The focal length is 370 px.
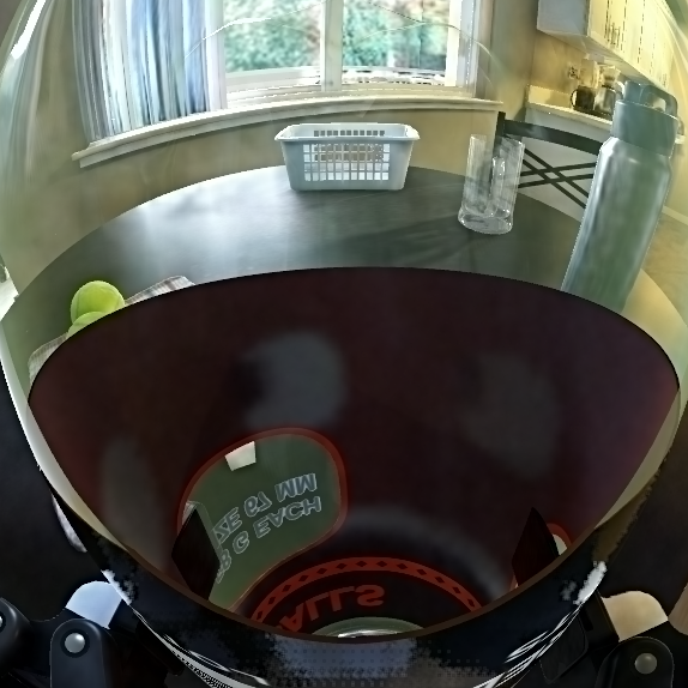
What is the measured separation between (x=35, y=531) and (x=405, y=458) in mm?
315

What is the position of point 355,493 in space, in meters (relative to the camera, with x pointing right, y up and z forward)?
(0.003, -0.045, 0.104)

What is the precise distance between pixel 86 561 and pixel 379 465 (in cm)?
25.4

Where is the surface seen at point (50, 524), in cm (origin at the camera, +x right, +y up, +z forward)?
(-23.8, -15.0, 20.6)

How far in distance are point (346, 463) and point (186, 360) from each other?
0.176 feet

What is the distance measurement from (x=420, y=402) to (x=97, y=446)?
7.0 centimetres

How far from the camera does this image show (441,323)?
0.08 meters

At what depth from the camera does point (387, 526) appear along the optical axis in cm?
10.8

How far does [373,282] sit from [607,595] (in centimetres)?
26.0

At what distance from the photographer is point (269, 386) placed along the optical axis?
8.5cm

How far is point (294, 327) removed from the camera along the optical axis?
0.08 meters

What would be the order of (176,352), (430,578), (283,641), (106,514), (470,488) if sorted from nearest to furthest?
(283,641) → (106,514) → (176,352) → (470,488) → (430,578)

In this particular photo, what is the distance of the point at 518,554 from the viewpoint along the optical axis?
70 millimetres

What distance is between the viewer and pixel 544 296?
0.06 metres

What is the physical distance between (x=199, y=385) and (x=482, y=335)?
2.35 inches

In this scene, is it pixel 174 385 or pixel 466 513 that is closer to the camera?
pixel 174 385

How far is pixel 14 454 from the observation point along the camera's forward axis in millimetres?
247

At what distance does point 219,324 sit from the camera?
2.88 inches

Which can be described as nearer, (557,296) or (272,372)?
(557,296)

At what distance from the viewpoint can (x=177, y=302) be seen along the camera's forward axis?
6.4 cm

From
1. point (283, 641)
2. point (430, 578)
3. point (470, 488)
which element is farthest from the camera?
point (430, 578)

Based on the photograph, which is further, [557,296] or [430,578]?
[430,578]

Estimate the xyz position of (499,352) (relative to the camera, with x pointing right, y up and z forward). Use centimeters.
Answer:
(3.2, -0.2, 7.1)
